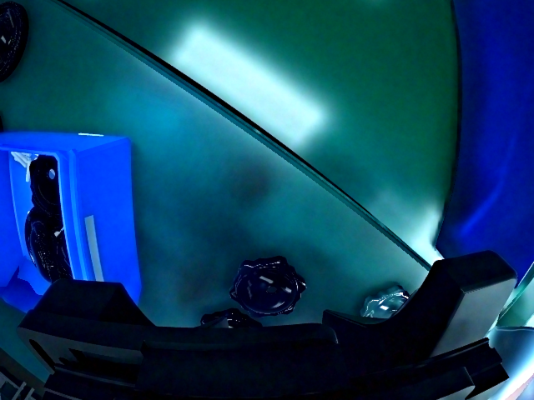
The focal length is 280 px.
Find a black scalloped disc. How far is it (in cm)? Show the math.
Position in the image: (265, 304)
Edges: (229, 292), (305, 281)
Span in the image = sqrt((305 - 229)^2 + (292 - 281)^2) = 77 px
Physical span ≈ 4.8 cm
Depth = focal length * physical span / span in the image = 280 * 4.8 / 77 = 17.5 cm
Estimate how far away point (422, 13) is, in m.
0.143
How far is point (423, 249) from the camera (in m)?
0.199
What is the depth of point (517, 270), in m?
0.194
